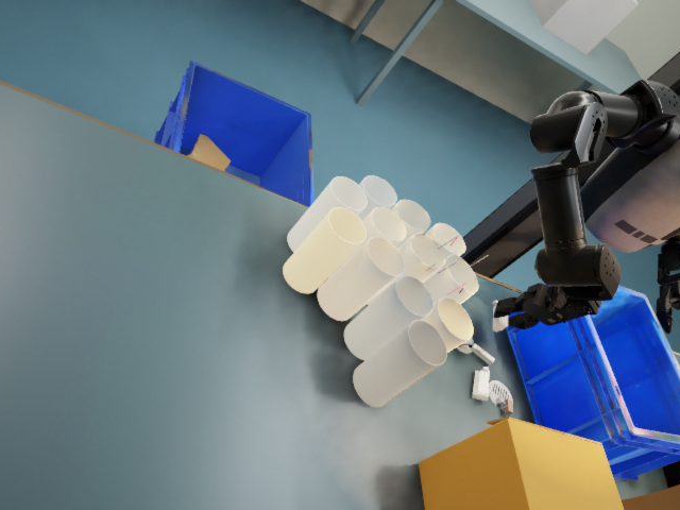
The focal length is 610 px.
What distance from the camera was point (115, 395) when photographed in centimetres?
90.7

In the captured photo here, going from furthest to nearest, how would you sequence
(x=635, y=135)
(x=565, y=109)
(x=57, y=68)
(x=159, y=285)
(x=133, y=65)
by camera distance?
1. (x=133, y=65)
2. (x=57, y=68)
3. (x=635, y=135)
4. (x=565, y=109)
5. (x=159, y=285)

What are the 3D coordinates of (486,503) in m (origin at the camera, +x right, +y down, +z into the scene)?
(0.233, 0.396, 0.982)

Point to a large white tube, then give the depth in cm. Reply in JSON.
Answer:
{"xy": [374, 267], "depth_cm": 112.6}

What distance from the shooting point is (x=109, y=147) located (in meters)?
1.177

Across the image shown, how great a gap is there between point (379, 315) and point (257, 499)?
39.2cm

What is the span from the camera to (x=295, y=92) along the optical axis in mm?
3089

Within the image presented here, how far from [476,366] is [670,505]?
464 millimetres

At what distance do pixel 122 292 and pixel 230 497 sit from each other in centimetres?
37.5

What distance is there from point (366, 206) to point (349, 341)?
27.0 centimetres

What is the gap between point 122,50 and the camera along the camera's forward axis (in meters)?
2.555

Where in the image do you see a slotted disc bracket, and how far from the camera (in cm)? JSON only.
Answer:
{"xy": [508, 405], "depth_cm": 135.1}

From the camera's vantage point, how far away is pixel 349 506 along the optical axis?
1020 millimetres

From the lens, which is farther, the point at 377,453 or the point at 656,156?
the point at 656,156

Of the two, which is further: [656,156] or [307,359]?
[656,156]

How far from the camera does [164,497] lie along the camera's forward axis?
863mm

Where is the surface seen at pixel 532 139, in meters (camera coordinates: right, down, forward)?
(0.367, -0.220, 1.178)

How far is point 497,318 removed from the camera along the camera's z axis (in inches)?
56.39

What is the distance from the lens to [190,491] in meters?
0.889
